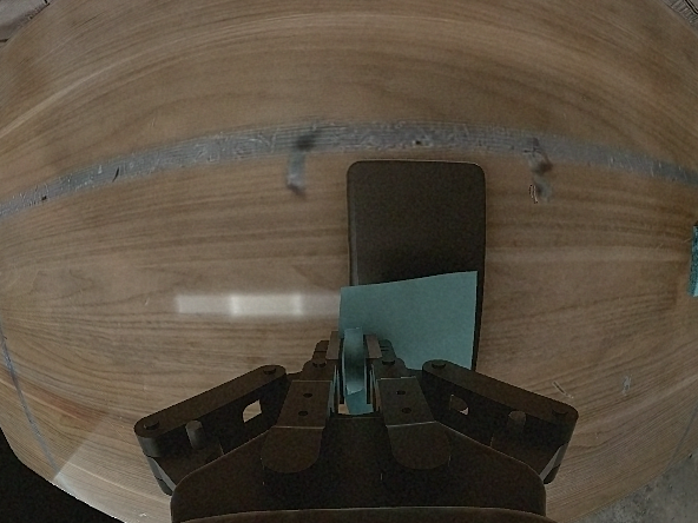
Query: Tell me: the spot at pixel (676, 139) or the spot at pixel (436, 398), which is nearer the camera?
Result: spot at pixel (436, 398)
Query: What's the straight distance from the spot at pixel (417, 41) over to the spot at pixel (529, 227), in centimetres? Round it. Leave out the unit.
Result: 15
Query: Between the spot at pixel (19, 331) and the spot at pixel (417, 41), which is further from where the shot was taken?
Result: spot at pixel (19, 331)
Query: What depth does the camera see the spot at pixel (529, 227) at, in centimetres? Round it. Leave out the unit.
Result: 19
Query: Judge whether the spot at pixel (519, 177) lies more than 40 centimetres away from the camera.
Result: no
